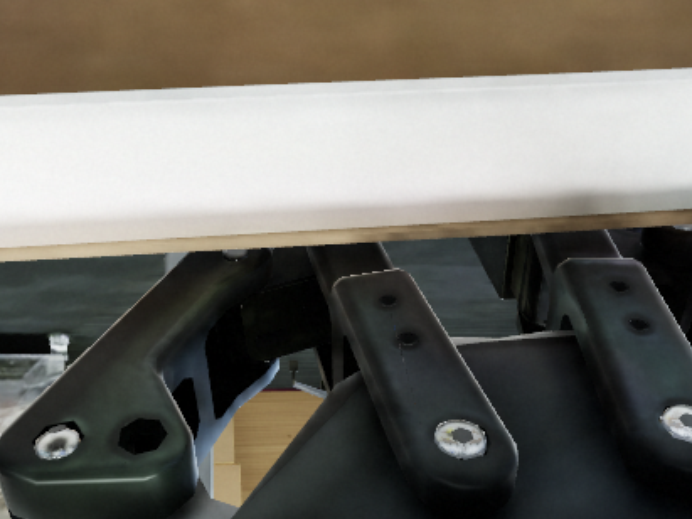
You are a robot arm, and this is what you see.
Q: Estimate depth: the surface at (647, 432).
a. 14.2 centimeters b. 8.0 centimeters
A: b
Q: is the surface at (229, 95) more distant from the lens than the surface at (233, 31)
a. Yes b. No
A: b
Q: What's the range from the camera to the surface at (440, 211)?
a. 11.5 centimeters b. 16.5 centimeters c. 8.1 centimeters d. 23.5 centimeters
A: a
Q: From the camera, how far is the surface at (526, 427)?
a. 9.0 centimeters b. 40.4 centimeters c. 19.0 centimeters
A: a
Q: What's the z-distance of the surface at (330, 420) from the camera?
a. 4.3 centimeters b. 9.2 centimeters
A: b
